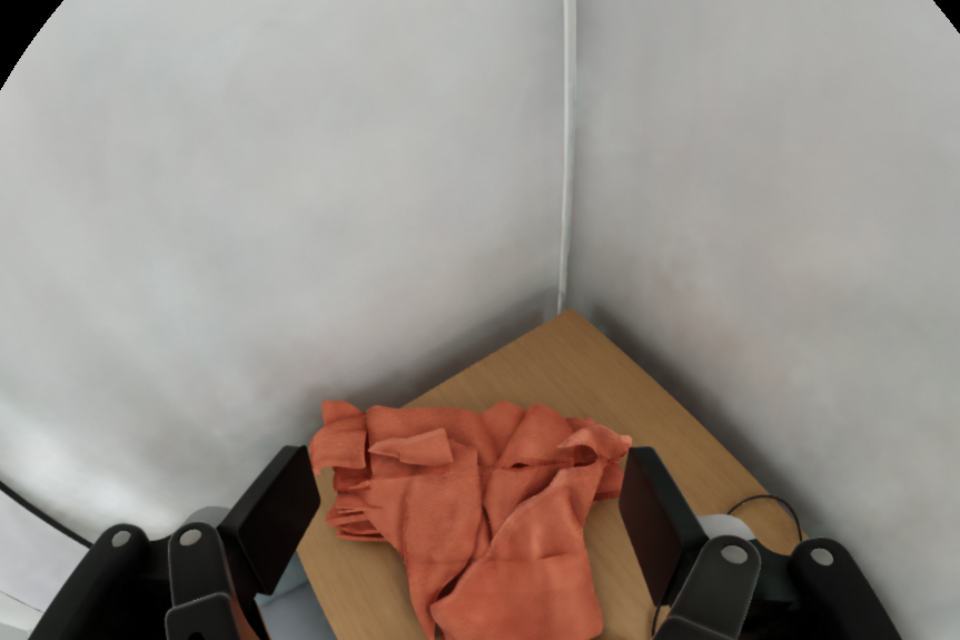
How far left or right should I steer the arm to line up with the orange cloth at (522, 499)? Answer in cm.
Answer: right: 2.9
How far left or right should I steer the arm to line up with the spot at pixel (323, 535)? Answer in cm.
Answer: left: 18.9
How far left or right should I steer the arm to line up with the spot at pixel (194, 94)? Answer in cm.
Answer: left: 23.2
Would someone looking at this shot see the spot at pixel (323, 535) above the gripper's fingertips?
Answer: no
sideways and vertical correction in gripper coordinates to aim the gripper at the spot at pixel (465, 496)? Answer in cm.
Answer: left: 1.8 and down: 14.7
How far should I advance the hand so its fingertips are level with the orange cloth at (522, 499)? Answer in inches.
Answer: 6.1
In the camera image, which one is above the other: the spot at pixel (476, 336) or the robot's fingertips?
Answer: the spot at pixel (476, 336)
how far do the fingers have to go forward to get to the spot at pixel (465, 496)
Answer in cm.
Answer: 16.3
